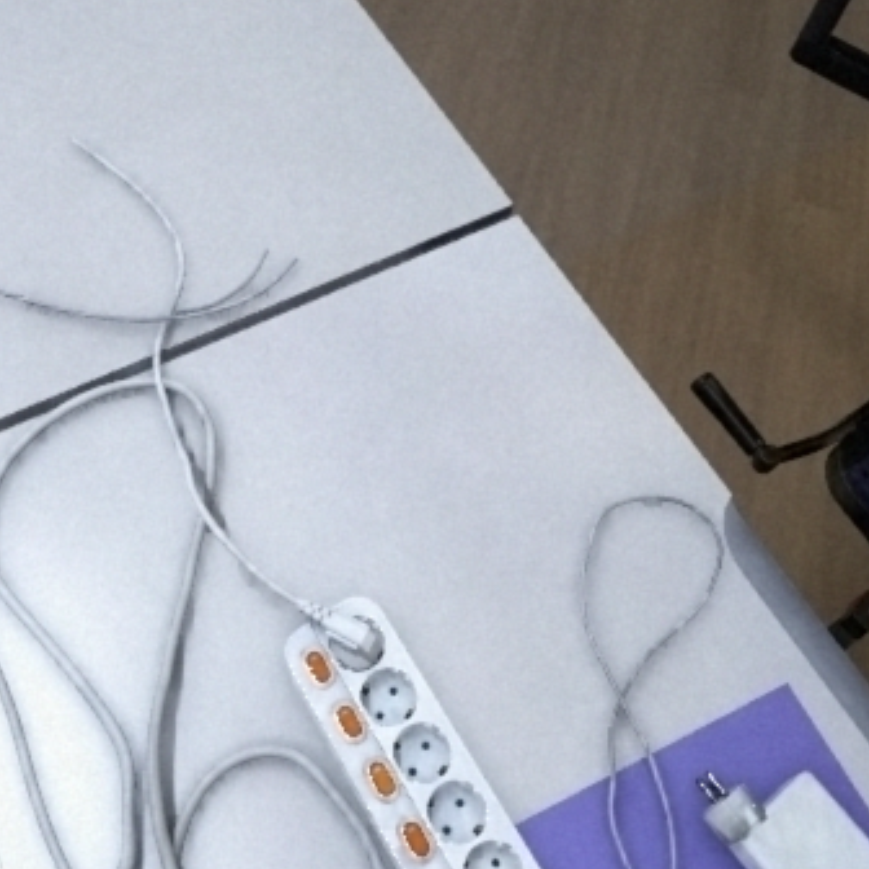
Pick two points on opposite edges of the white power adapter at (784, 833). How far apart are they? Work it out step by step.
Physical span ≈ 7.6 cm
Edges: (745, 868), (830, 794)
Span in pixels = √((830 − 745)² + (868 − 794)²) = 113 px
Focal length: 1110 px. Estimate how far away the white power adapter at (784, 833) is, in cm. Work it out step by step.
Distance from the camera = focal length × physical span / span in pixels = 1110 × 7.6 / 113 = 74.7 cm
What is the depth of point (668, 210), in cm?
197.6
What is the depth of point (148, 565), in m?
0.82
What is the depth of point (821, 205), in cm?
200.8
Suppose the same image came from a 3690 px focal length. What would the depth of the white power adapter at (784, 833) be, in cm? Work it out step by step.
Distance from the camera = focal length × physical span / span in pixels = 3690 × 7.6 / 113 = 248.2 cm
